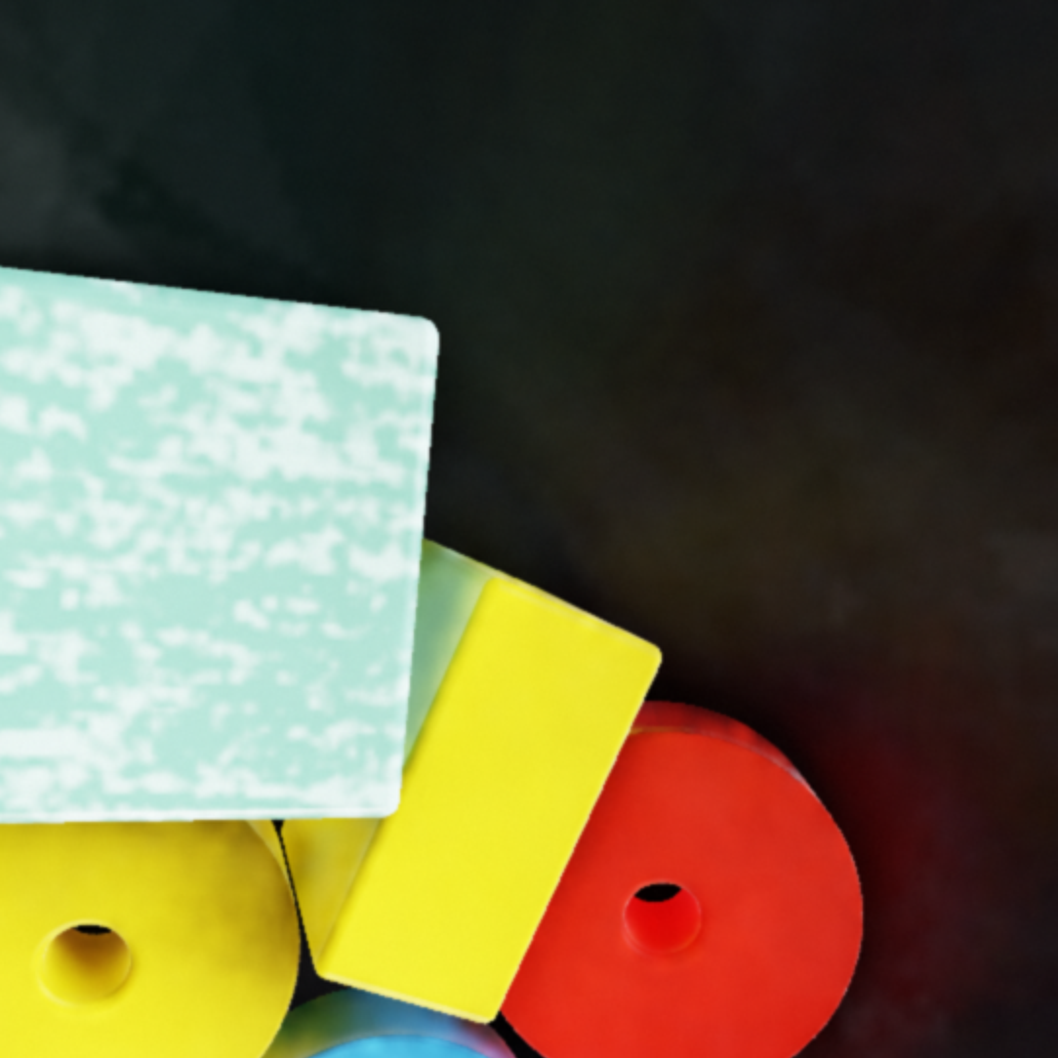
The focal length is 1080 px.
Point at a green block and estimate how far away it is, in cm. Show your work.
Location: (225, 549)
Opposite edges: (140, 283), (149, 819)
Span in the image = √((149 - 140)² + (819 - 283)²) = 536 px
Physical span ≈ 3.2 cm
Depth = focal length × physical span / span in the image = 1080 × 3.2 / 536 = 6.4 cm
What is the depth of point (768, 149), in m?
0.08
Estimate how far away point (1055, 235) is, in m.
0.07
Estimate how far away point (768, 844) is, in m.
0.10
